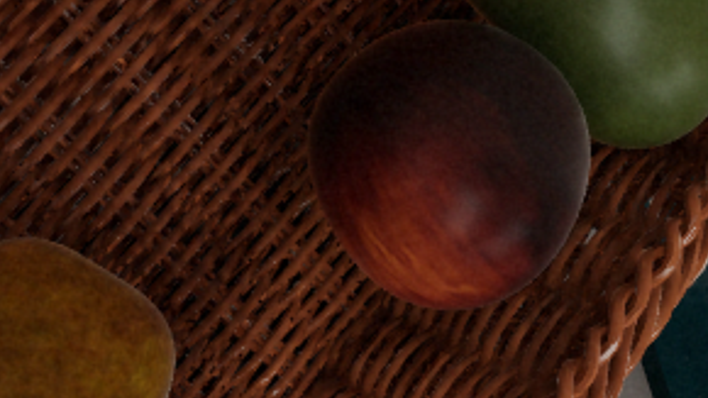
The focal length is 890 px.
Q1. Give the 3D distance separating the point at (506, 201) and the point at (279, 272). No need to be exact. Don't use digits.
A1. Eight centimetres

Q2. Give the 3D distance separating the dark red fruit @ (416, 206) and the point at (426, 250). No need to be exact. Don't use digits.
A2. One centimetre

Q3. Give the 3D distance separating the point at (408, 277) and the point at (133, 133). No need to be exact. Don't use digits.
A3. Seven centimetres

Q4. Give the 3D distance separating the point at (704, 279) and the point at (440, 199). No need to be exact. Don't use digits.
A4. Seventeen centimetres

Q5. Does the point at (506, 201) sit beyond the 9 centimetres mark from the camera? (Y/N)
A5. Y

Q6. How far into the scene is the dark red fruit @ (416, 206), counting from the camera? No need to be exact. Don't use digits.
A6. Eighteen centimetres

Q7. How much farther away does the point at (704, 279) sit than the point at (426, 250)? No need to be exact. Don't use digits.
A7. Thirteen centimetres

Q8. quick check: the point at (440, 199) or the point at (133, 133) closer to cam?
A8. The point at (440, 199)

